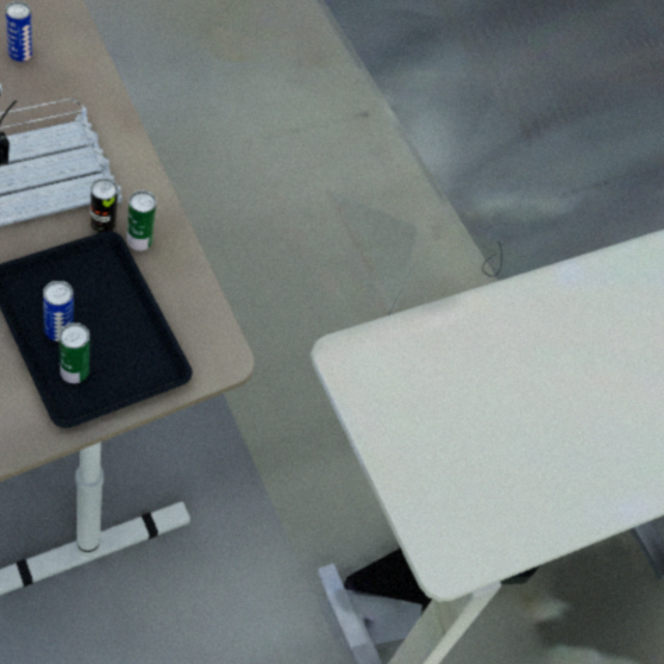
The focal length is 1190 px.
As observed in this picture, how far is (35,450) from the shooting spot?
7.043ft

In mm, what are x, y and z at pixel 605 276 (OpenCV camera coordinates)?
(596, -121, 2578)

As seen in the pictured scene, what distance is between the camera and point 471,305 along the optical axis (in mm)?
2474

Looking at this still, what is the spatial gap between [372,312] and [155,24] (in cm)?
129.5

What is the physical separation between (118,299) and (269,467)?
39.11 inches

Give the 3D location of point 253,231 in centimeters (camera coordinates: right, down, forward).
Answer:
(-23.6, -30.4, 359.8)

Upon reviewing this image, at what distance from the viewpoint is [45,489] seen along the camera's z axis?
10.045ft

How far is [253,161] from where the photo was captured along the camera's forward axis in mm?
3741

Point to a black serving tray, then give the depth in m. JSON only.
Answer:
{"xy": [130, 340], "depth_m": 2.293}

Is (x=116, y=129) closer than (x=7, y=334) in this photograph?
No

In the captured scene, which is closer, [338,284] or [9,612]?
[9,612]

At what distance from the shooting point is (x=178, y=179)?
11.981 feet

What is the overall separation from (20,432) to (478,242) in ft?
6.313

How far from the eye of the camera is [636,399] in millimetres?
2422

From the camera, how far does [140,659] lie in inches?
113.54

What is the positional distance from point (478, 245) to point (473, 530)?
1654 mm

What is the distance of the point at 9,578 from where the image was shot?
288.8 cm

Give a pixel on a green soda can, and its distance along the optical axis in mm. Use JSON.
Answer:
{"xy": [80, 359], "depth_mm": 2152}

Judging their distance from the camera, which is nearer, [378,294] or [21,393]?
[21,393]
